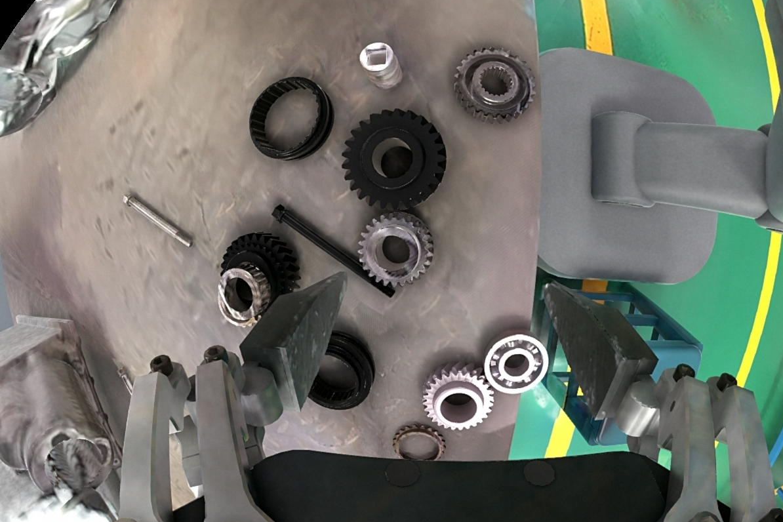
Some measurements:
What horizontal-and-vertical displacement aligns the gripper with the steel ball bearing at (522, 340), in meters? Number only. Count right and up as positive.
+0.064, -0.088
Would the hand remain short of the steel ball bearing at (522, 340) following a 0.2 m forward move along its axis?
Nope
How far is it, along the gripper's heading, from the fingertips to the spot at pixel (345, 366), in meters? Number only.
0.103
fingertips—the large black helical gear at (374, 140) distance, in meters? Number only.
0.125
Could you work out the full three-part move from my fingertips to the grey helical gear at (452, 380), in meters? Number only. Positive means right and up and forward.
+0.012, -0.121, +0.081
Is the dark synchro sleeve at (324, 101) leftwards compared to the claw?
Yep
